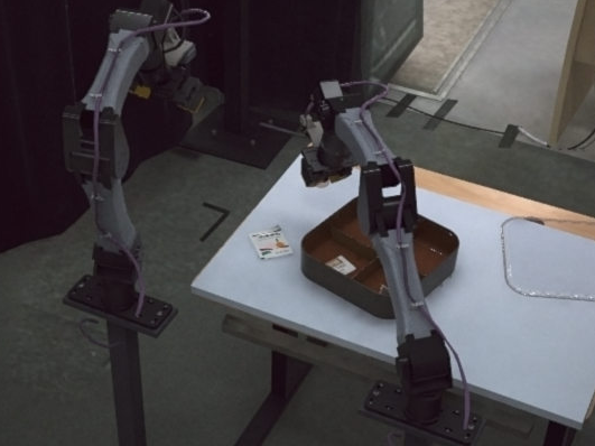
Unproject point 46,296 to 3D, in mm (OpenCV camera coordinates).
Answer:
(-674, 197, 3107)

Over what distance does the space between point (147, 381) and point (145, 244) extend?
53.2 cm

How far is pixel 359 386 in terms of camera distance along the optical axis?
113.49 inches

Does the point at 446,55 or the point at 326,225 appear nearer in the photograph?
the point at 326,225

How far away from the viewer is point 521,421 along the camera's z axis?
2.089 metres

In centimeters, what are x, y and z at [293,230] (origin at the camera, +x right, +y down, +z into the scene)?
(-0.9, 1.5, 242.1)

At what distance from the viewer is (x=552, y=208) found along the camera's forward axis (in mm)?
2536

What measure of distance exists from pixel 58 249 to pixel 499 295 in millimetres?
1454

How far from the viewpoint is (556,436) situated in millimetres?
2473

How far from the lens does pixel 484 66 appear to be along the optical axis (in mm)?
4121

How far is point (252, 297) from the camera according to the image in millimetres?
2255

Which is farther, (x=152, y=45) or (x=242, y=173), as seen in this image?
(x=242, y=173)

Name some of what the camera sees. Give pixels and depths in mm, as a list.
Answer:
- white printed packet (266, 242): 2377 mm
- clear rounded-square panel (592, 273): 2327 mm

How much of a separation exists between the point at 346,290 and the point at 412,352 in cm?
33.2

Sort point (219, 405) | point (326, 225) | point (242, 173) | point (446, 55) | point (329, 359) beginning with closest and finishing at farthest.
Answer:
point (329, 359) → point (326, 225) → point (219, 405) → point (242, 173) → point (446, 55)

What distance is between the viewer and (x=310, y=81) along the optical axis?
12.359 feet

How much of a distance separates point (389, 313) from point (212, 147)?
1.576m

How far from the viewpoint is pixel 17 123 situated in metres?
3.004
